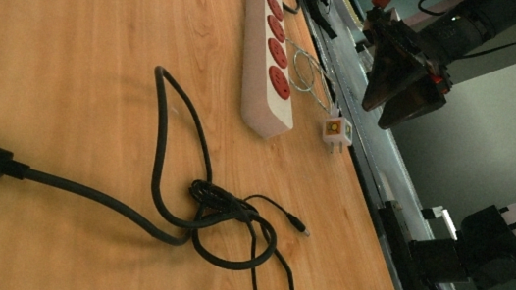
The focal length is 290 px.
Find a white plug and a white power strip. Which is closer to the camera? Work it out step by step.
White plug: at (338, 129), depth: about 40.3 cm
White power strip: at (272, 110), depth: about 25.2 cm
Depths: 25.2 < 40.3
Closer to the camera: white power strip
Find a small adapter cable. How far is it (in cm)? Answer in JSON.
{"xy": [228, 204], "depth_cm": 19.3}
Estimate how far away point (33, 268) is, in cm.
10.8
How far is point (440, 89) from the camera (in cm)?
36.5
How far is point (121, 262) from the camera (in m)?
0.13
